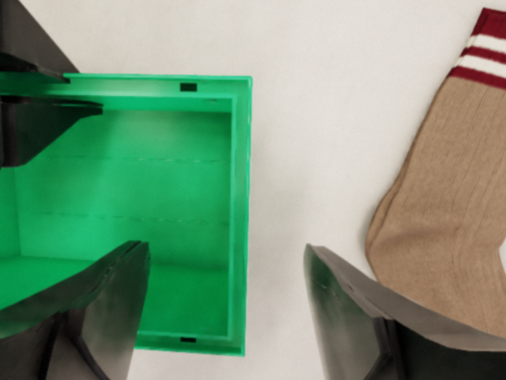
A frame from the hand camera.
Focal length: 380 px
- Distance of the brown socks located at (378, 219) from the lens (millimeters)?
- 272 mm
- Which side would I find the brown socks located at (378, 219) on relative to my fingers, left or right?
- right
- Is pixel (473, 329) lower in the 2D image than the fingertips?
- yes
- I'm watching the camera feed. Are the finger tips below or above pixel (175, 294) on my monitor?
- above
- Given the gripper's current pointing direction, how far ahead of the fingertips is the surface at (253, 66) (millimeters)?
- 171 mm
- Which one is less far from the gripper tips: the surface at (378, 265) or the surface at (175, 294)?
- the surface at (175, 294)
